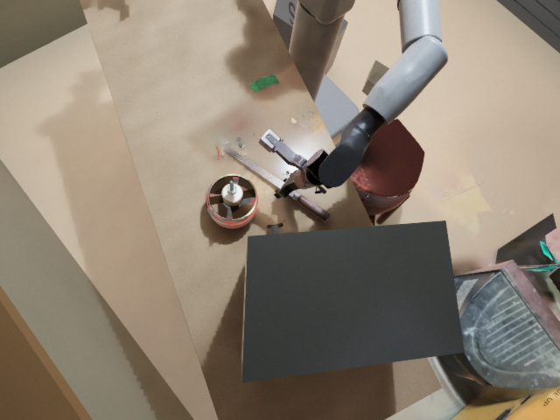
Q: The large dark grey box at pixel (x=311, y=321) from the flat metal file at pixel (x=263, y=174), distance in metres?
A: 0.54 metres
Q: Is the separation between the spot at pixel (x=290, y=293) and the camera under 1 metre?
A: Yes
Q: For this image, is the flat metal file at pixel (x=263, y=174) less than 2 metres away from the camera?
A: Yes
Q: Give me the depth of the green sandpaper strip at pixel (x=255, y=87). Use metres.
A: 1.13 metres
Q: Is the gap between the camera and the spoked wheel at pixel (x=231, y=195) smaller than 2 metres?
A: Yes
Q: Work out how far the spoked wheel at pixel (x=231, y=195) is from the green sandpaper strip at pixel (x=255, y=87). Use metres.
A: 0.45 metres
Q: what depth is the large dark grey box at pixel (x=311, y=321) at
Use metres.
A: 0.60 metres
